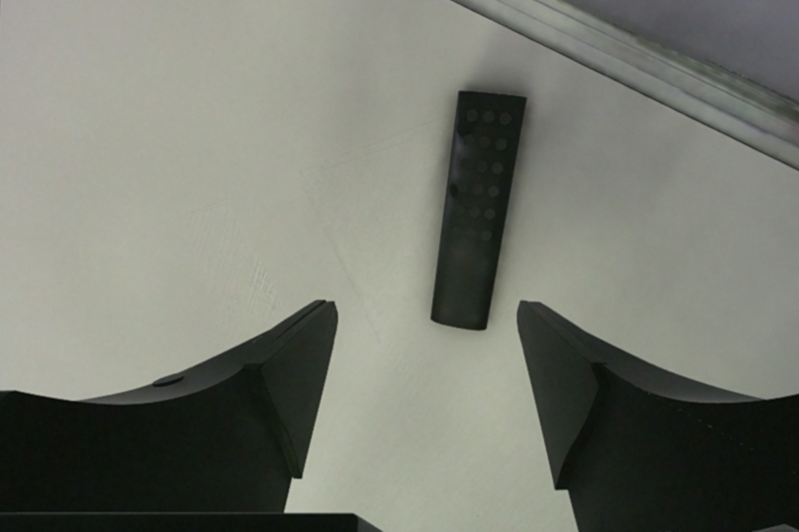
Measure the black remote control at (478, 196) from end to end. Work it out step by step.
Physical span ≈ 15.0 cm
Endpoints: (459, 328), (493, 93)
Span in the image = √((493 − 459)² + (328 − 93)²) = 237 px
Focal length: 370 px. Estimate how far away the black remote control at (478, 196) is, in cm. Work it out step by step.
Depth = focal length × physical span ÷ span in the image = 370 × 15.0 ÷ 237 = 23.4 cm
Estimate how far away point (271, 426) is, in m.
0.11
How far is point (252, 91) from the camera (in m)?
0.25
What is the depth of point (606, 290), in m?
0.25
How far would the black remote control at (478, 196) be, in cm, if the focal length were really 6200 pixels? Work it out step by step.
Depth = focal length × physical span ÷ span in the image = 6200 × 15.0 ÷ 237 = 392.4 cm
